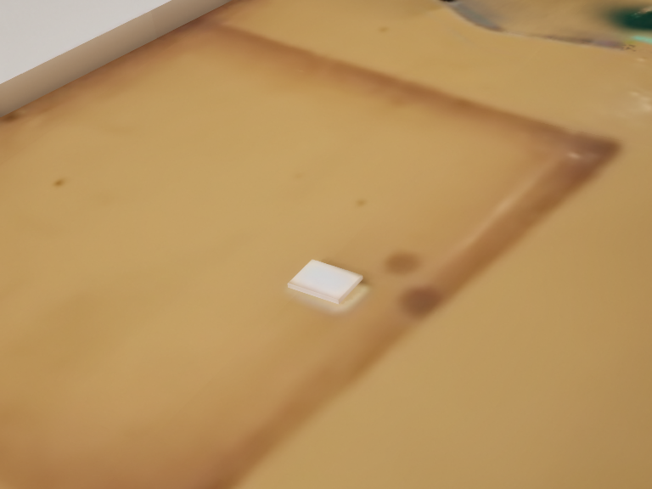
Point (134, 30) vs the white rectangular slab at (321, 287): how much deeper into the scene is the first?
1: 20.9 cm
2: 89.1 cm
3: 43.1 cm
1
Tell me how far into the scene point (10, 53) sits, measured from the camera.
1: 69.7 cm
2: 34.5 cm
1
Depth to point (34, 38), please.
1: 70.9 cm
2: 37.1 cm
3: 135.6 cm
1
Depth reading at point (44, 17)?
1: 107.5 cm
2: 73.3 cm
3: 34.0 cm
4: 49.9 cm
2
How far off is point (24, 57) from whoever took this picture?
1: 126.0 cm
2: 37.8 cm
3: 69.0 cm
3
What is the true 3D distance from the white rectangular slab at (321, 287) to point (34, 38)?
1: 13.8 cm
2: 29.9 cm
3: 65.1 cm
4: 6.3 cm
2
